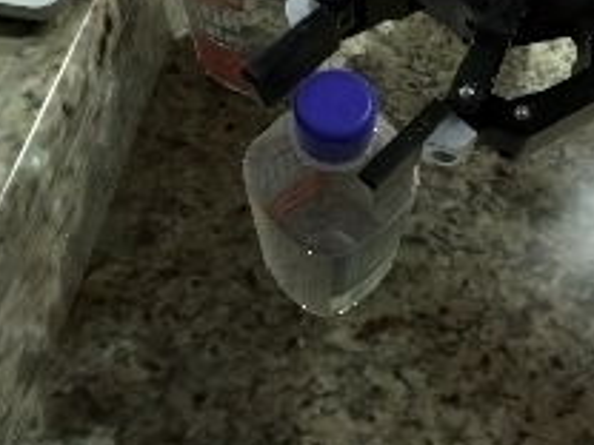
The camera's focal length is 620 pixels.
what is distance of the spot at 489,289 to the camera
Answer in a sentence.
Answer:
The camera's distance to the spot at 489,289 comes out to 36.7 cm.
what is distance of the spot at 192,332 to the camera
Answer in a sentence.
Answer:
The camera's distance to the spot at 192,332 comes out to 36.8 cm.
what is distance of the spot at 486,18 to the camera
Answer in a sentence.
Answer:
The camera's distance to the spot at 486,18 comes out to 19.4 cm.
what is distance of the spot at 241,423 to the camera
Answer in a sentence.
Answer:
The camera's distance to the spot at 241,423 comes out to 35.1 cm.
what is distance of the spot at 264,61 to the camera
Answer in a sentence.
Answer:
The camera's distance to the spot at 264,61 comes out to 20.7 cm.
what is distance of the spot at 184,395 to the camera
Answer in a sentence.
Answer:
The camera's distance to the spot at 184,395 comes out to 35.7 cm.
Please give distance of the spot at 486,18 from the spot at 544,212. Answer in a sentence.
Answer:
In the real scene, the spot at 486,18 and the spot at 544,212 are separated by 22.1 cm, point to point.
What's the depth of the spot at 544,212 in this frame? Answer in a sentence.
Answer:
Along the camera's viewing axis, the spot at 544,212 is 38.3 cm out.
